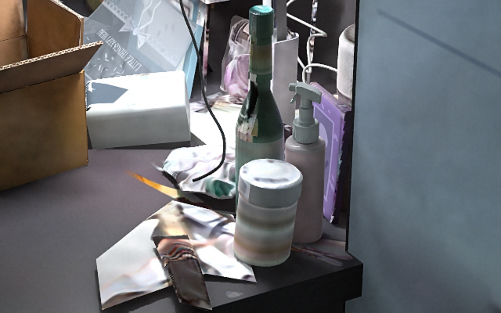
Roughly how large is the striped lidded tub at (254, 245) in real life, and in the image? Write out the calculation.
Real size ≈ 11.1 cm
Edges: (258, 266), (273, 158)
Size in the image = √((273 − 258)² + (266 − 158)²) = 109 px
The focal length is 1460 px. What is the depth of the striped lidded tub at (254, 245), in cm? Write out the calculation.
Depth = focal length × real size / size in the image = 1460 × 11.1 / 109 = 148.7 cm
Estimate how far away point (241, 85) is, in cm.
180.6
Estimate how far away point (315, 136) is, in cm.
149.8
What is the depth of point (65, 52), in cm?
157.5
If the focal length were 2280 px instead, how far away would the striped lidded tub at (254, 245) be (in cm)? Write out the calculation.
Depth = focal length × real size / size in the image = 2280 × 11.1 / 109 = 232.2 cm
